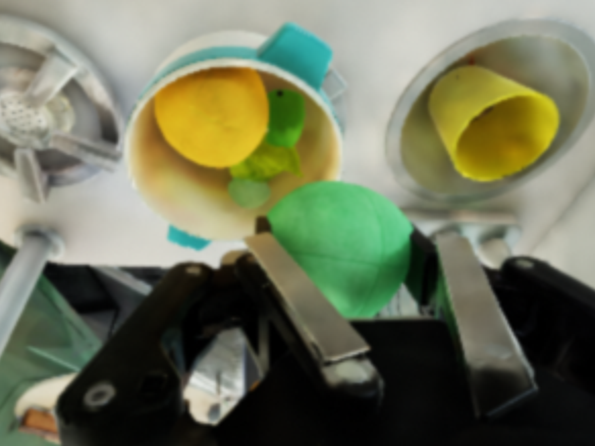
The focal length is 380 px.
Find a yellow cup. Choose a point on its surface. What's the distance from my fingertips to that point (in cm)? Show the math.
Where the fingertips would meet: pixel (329, 233), depth ≈ 17.2 cm
Yellow cup: pixel (532, 115), depth ≈ 30.1 cm
Forward = object depth - fingertip depth = 30.1 - 17.2 = 12.9 cm
Right of the fingertips ≈ 18.2 cm
Down from the fingertips ≈ -8.3 cm
Total distance = sqrt(forward^2 + right^2 + down^2) = sqrt(12.9^2 + 18.2^2 + (-8.3)^2) = 23.8 cm
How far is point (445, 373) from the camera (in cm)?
7.8
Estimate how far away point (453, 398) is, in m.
0.072
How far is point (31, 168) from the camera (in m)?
0.280
